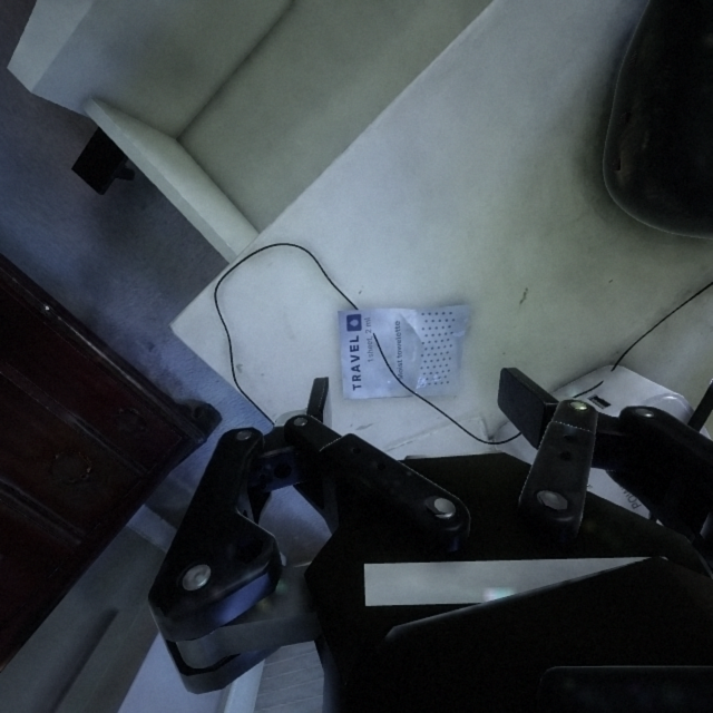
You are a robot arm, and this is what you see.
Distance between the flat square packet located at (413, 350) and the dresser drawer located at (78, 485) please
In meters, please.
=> Approximately 0.729 meters.
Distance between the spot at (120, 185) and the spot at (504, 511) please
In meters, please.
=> Approximately 1.033 meters.
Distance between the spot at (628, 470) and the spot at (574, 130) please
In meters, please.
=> Approximately 0.162 meters.
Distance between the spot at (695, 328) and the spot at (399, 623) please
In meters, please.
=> Approximately 0.257 meters.
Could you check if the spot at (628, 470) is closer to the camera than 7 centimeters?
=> No.
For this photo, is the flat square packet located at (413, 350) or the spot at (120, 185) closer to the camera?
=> The flat square packet located at (413, 350) is the nearer one.
